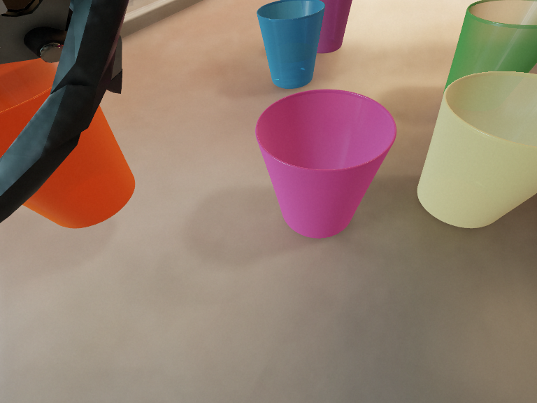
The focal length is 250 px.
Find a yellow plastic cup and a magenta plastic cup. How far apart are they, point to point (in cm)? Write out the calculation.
Yellow plastic cup: pixel (498, 175), depth ~ 13.8 cm
Magenta plastic cup: pixel (335, 144), depth ~ 19.5 cm
Gap across the image ~ 8.0 cm
Depth gap = 19.5 - 13.8 = 5.7 cm
Straight-line distance = sqrt(gap across the image**2 + depth gap**2) = sqrt(8.0**2 + 5.7**2) = 9.8 cm
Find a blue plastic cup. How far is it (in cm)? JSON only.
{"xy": [290, 26], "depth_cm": 27.5}
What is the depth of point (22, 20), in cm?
7.2
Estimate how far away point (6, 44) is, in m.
0.075
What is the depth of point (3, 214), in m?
0.039
